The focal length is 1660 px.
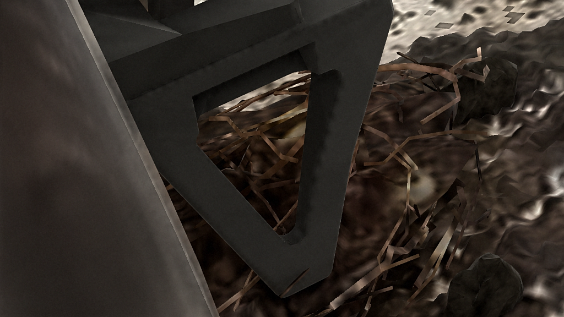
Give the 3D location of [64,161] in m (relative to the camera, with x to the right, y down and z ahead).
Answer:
(-0.033, 0.000, 0.252)

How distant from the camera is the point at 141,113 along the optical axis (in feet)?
1.132

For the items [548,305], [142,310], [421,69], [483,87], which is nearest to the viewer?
[142,310]

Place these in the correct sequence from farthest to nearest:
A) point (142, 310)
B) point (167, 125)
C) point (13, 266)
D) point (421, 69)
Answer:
1. point (421, 69)
2. point (167, 125)
3. point (142, 310)
4. point (13, 266)

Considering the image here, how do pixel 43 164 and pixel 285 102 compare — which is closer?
pixel 43 164

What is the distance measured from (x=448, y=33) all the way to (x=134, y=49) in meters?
0.234

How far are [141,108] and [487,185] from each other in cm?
14.9

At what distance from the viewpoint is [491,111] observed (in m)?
0.497

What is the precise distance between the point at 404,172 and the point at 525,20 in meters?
0.135

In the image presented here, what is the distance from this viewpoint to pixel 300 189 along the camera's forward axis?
0.393 metres

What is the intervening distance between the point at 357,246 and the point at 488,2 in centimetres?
17.7

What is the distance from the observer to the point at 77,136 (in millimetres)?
255

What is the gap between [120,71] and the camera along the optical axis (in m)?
0.341

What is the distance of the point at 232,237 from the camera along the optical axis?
0.383 meters

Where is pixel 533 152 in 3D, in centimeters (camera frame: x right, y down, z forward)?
(7.2, -0.2, 47.3)

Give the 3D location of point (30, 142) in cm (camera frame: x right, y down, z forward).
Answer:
(-3.7, -0.2, 24.6)

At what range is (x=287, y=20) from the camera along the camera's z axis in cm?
35.2

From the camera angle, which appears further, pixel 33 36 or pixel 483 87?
pixel 483 87

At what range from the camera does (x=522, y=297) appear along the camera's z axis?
41.9 cm

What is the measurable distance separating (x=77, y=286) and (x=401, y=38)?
0.327 meters

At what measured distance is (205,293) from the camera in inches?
12.21

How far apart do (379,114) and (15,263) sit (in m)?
0.227
